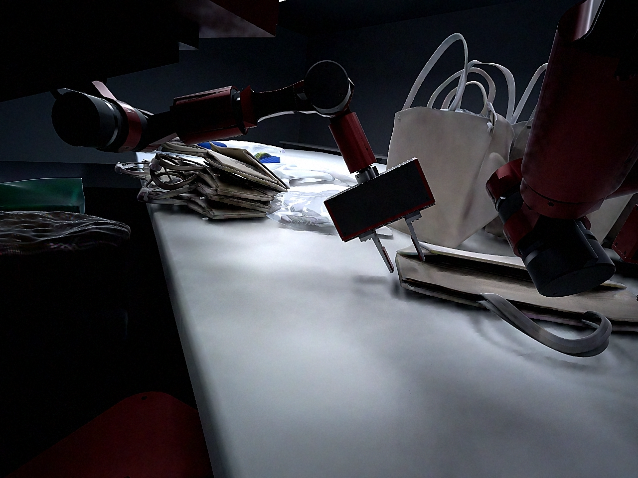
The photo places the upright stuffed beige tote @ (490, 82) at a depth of 957 mm.
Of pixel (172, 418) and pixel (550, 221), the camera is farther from pixel (172, 418).
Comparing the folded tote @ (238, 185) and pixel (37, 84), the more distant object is the folded tote @ (238, 185).
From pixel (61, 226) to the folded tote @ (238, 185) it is 789 mm.
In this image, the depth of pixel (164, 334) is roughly 1599 mm.
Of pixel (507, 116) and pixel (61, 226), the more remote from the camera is pixel (61, 226).
